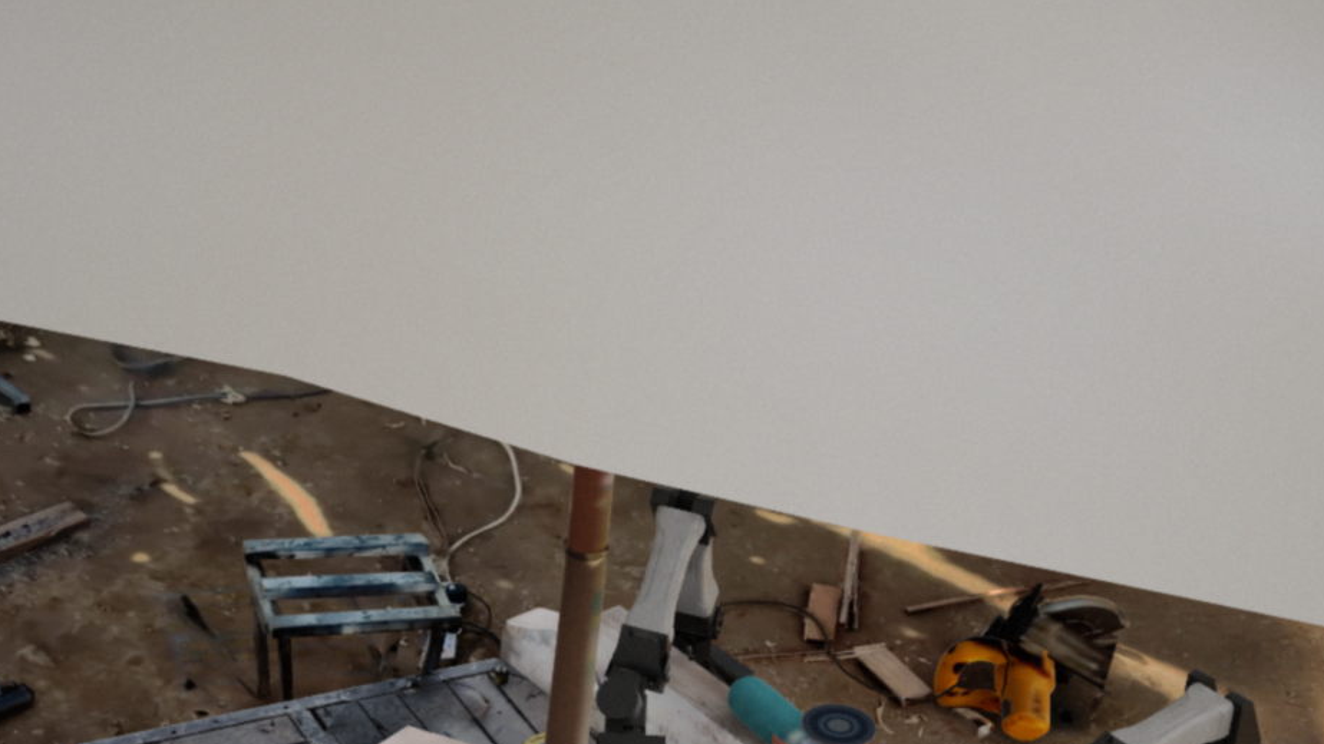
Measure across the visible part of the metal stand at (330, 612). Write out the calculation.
True size ~ 36.8 cm
Edges: (252, 622), (448, 599)
Apparent size = sqrt((448 - 252)**2 + (622 - 599)**2) = 197 px
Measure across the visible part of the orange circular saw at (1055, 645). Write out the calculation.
True size ~ 34.0 cm
Edges: (972, 709), (1113, 602)
Apparent size = sqrt((1113 - 972)**2 + (709 - 602)**2) = 177 px
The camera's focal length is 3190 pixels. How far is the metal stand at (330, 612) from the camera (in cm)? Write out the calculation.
Distance from the camera = focal length * true size / apparent size = 3190 * 36.8 / 197 = 595.9 cm
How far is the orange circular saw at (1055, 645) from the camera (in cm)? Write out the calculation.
Distance from the camera = focal length * true size / apparent size = 3190 * 34.0 / 177 = 612.8 cm
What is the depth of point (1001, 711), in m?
5.93
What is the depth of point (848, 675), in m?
6.07
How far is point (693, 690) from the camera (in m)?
4.47
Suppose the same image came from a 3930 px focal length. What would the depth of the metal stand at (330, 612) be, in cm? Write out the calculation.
Distance from the camera = focal length * true size / apparent size = 3930 * 36.8 / 197 = 734.1 cm
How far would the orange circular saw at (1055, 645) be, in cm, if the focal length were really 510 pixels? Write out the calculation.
Distance from the camera = focal length * true size / apparent size = 510 * 34.0 / 177 = 98.0 cm
